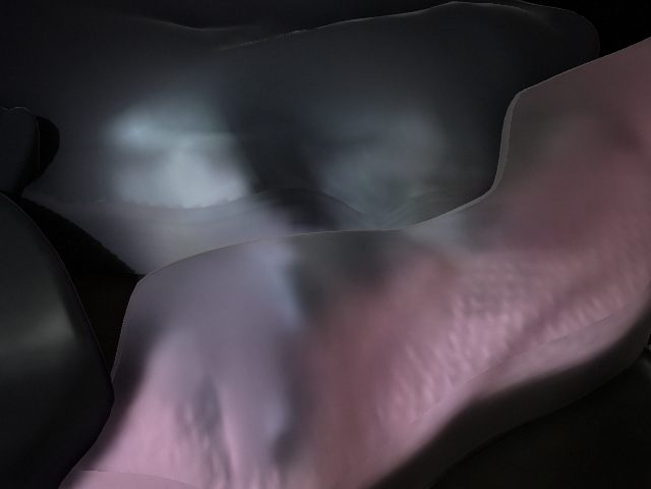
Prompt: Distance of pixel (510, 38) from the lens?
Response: about 19.1 inches

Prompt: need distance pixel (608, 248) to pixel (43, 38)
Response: about 6.5 inches

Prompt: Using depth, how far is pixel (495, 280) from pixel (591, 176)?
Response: about 1.8 inches

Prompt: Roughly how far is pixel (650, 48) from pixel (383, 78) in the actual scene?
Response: about 2.9 inches

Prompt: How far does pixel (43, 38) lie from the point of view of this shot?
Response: about 18.7 inches

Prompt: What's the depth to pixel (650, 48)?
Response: about 18.5 inches

